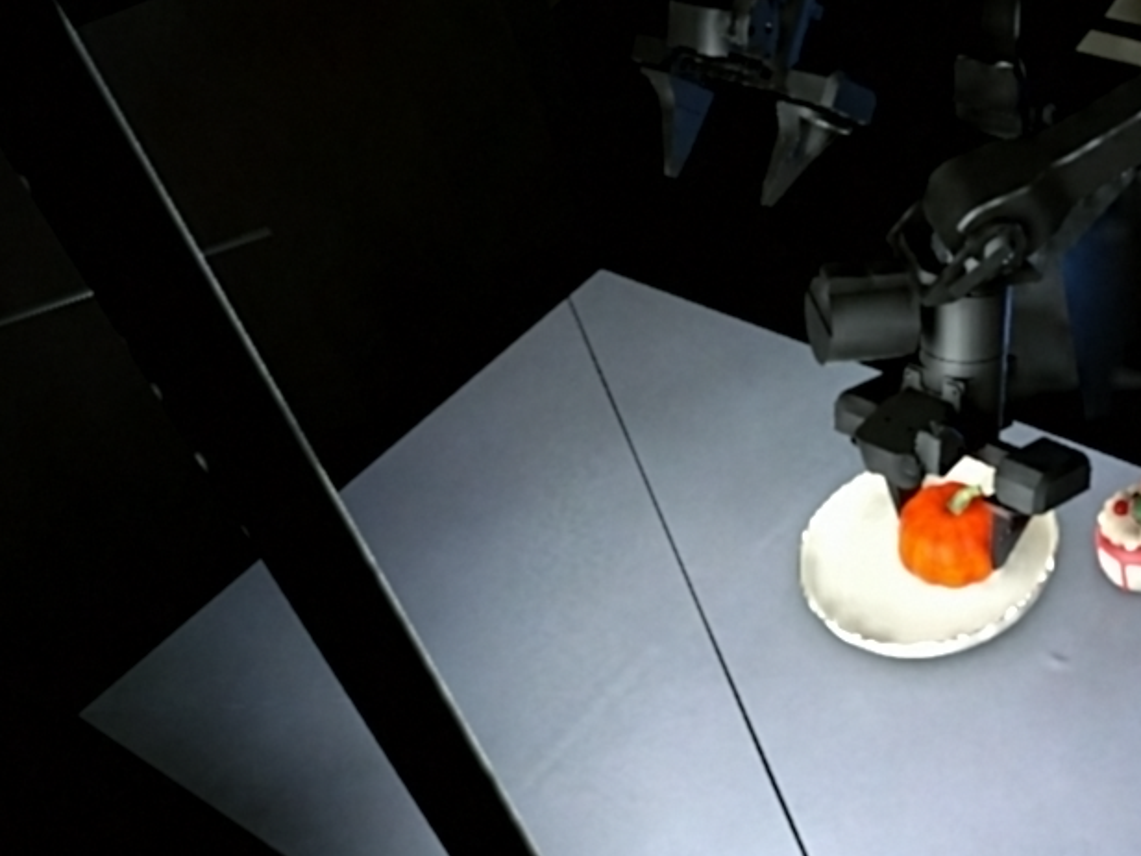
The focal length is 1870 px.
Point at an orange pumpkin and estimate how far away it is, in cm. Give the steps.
Position in the image: (929, 544)
Opposite edges: (941, 484), (947, 589)
Span in pixels = √((947 - 941)² + (589 - 484)²) = 105 px
Actual span ≈ 7.6 cm
Depth = focal length · actual span / span in pixels = 1870 · 7.6 / 105 = 135.4 cm
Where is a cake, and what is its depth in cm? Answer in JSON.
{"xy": [1138, 518], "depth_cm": 131.0}
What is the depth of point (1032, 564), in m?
1.375
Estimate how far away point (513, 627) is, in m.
1.458
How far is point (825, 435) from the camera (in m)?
1.530
